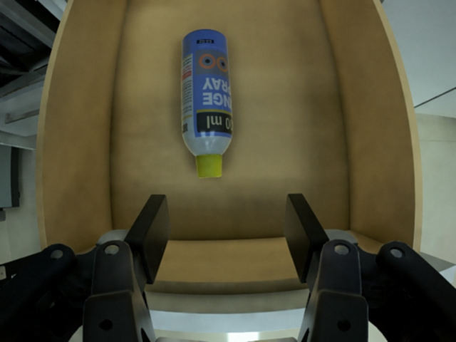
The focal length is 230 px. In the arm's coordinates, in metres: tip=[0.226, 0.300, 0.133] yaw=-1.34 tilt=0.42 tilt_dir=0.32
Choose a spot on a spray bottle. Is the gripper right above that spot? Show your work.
Spray bottle: pixel (198, 125)
Going straight down, the gripper lands at: (233, 192)
Error right in the picture ≈ -0.040 m
Error up in the picture ≈ 0.078 m
Picture right, in the arm's axes = (cos(yaw), sin(yaw)) = (cos(-1.34), sin(-1.34)) = (0.229, -0.973)
Picture up, in the arm's axes = (-sin(yaw), cos(yaw)) = (0.973, 0.229)
Move = error right · picture right + error up · picture up = -0.040 · (0.229, -0.973) + 0.078 · (0.973, 0.229) = (0.067, 0.057) m
Target = tip + move = (0.226, 0.300) + (0.067, 0.057) = (0.293, 0.357) m
Length of the move = √(0.067² + 0.057²) = 0.088 m
Lined up (within 0.02 m)? 0.088 ≥ 0.02, so no
